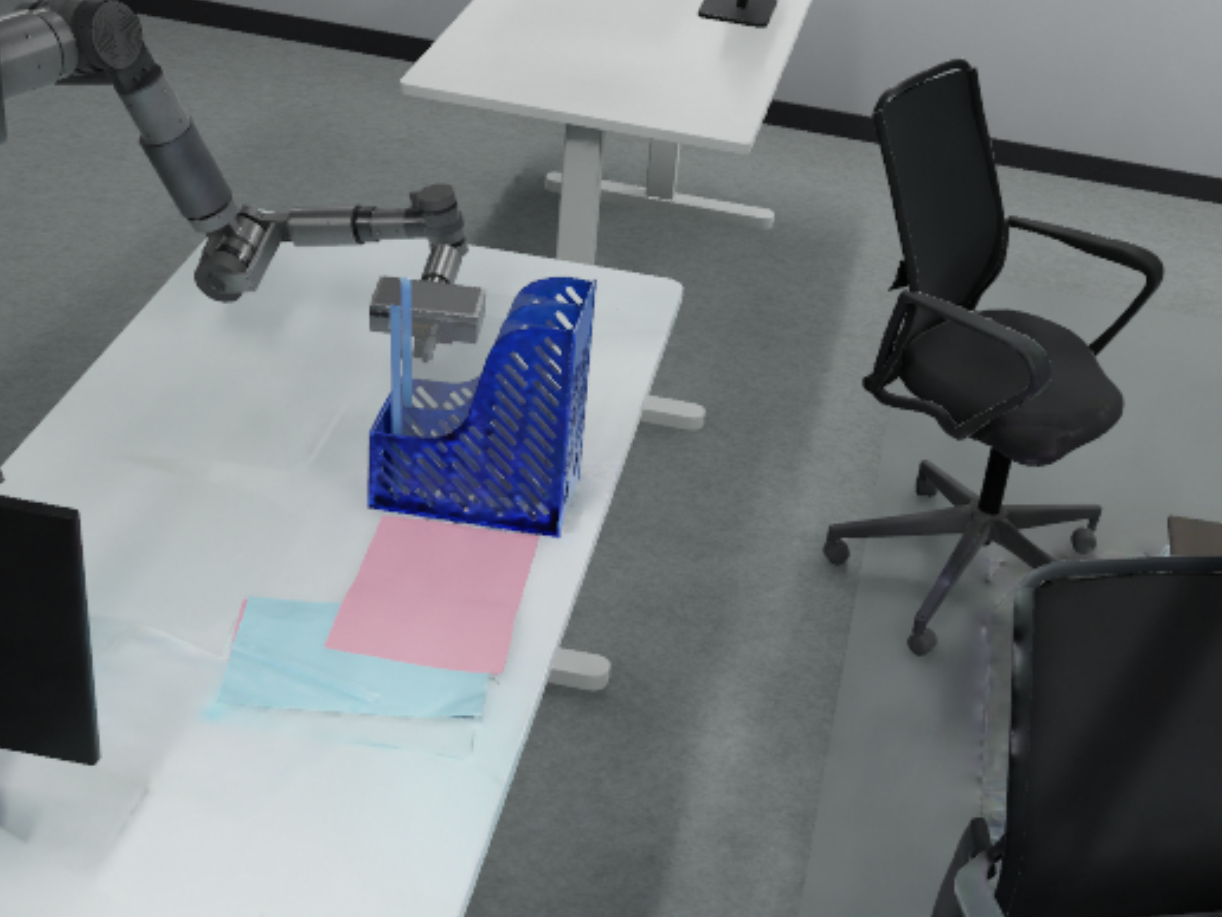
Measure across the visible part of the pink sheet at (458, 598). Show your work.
Actual size ≈ 21.6 cm
Endpoints: (353, 581), (518, 609)
Size in pixels = √((518 - 353)² + (609 - 581)²) = 167 px
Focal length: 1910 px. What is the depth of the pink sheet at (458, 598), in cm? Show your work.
Depth = focal length × actual size / size in pixels = 1910 × 21.6 / 167 = 247.0 cm
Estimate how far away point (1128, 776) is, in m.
2.313
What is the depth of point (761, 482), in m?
4.283
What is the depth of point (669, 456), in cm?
432.4
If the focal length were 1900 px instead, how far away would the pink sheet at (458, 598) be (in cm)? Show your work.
Depth = focal length × actual size / size in pixels = 1900 × 21.6 / 167 = 245.7 cm
